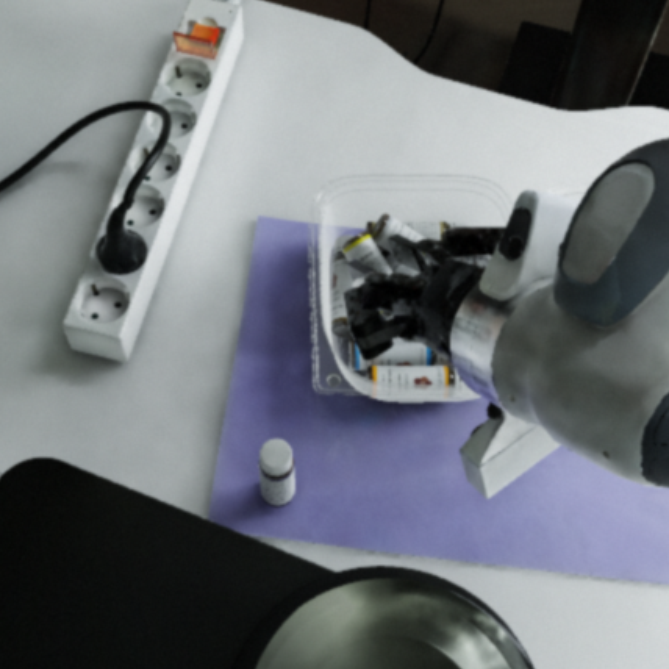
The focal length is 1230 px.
Query: Is the white cylindrical container at (x=279, y=491) more remote from the camera than point (x=203, y=128)? Answer yes or no.
Result: no
Query: Is point (x=557, y=533) more remote from the camera than point (x=386, y=618)? Answer yes or no.
Result: yes
Query: Is the black power cord at (x=77, y=125) more remote from the camera than point (x=271, y=574)? Answer yes or no.
Result: yes
Query: the depth at point (x=228, y=11)?
Result: 1.021 m
Query: If I'm looking through this camera, how far away is point (x=388, y=116)?
Result: 1.029 m
Query: What's the camera depth reading for point (x=177, y=83)?
Result: 1.008 m
